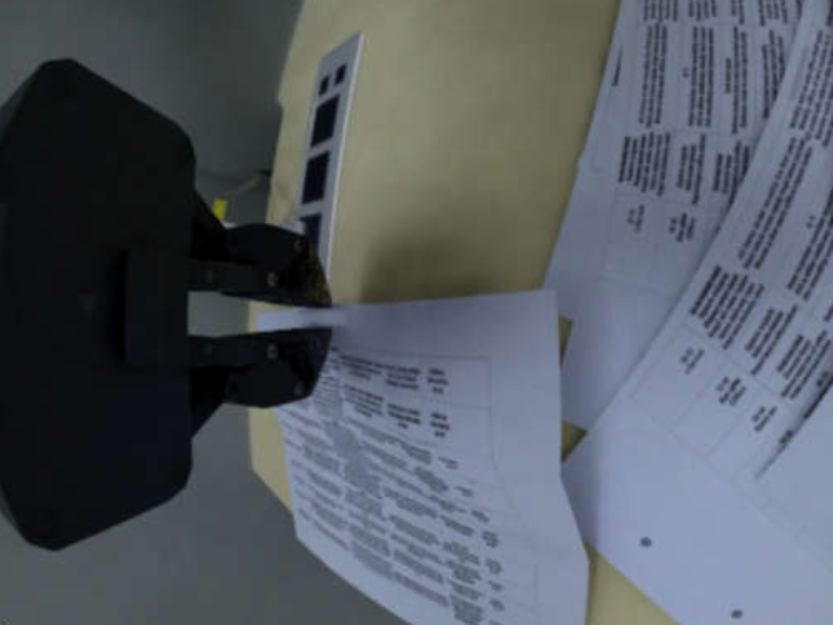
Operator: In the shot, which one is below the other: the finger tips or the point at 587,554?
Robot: In the shot, the point at 587,554 is below the finger tips.
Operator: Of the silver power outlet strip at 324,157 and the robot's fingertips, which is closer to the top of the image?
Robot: The silver power outlet strip at 324,157 is nearer the top of the image than the robot's fingertips.
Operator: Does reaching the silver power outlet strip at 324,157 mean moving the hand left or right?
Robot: Should be left.
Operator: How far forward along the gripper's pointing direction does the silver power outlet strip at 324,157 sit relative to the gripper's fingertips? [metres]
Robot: 0.051 metres.
